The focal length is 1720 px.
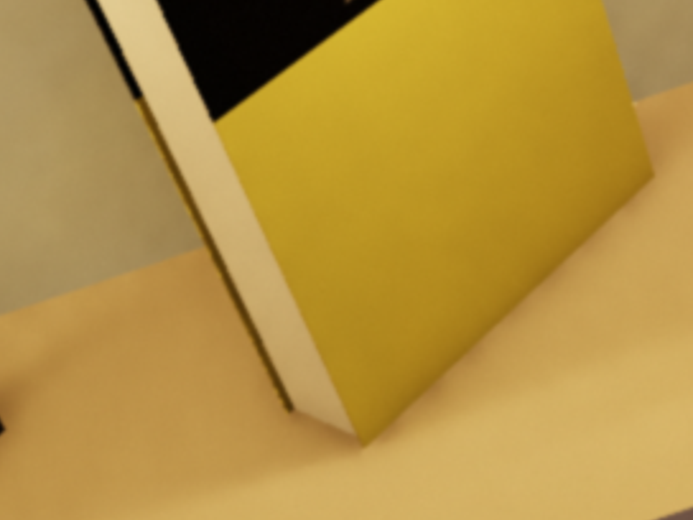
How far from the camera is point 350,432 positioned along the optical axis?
2.028 ft

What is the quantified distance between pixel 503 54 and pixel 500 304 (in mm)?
94

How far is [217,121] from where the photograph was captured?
539 mm

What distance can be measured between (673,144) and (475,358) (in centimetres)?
13.8

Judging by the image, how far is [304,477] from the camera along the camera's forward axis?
0.61m

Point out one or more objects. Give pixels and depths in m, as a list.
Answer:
- black yellow book (309, 36): 0.555 m

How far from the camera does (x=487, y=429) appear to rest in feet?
1.96

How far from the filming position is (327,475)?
60.9 cm

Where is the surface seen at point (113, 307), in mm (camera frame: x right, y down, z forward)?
(-97, 19, 748)

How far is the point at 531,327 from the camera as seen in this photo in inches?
24.98

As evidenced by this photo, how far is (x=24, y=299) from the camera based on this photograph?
2.530 ft

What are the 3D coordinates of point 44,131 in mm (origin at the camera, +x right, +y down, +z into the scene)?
(-123, -53, 727)

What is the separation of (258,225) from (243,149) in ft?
0.10

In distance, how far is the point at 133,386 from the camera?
0.69 metres

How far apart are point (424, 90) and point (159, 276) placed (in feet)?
0.67
